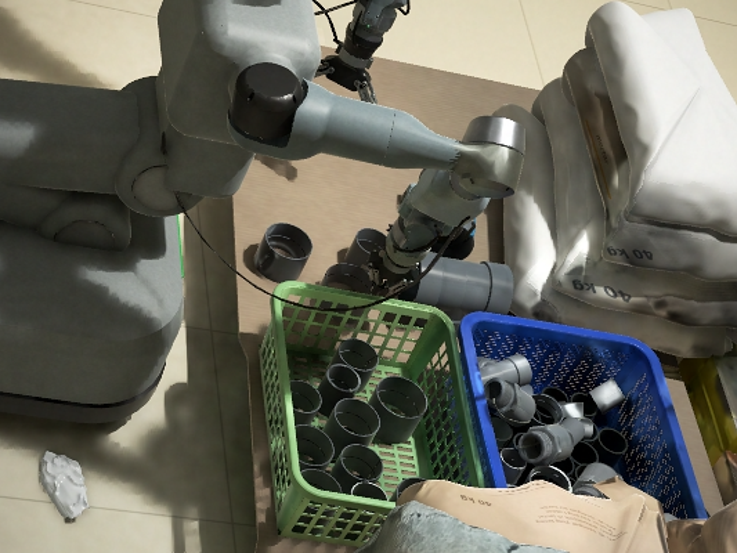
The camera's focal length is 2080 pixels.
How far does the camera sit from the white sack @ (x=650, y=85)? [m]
3.70 m.
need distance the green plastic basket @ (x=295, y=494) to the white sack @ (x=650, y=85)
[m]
1.02 m.
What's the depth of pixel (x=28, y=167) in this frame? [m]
3.32 m.
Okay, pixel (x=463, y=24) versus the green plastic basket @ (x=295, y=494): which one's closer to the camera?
The green plastic basket @ (x=295, y=494).
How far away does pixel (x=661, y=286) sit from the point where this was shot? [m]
3.76 m.
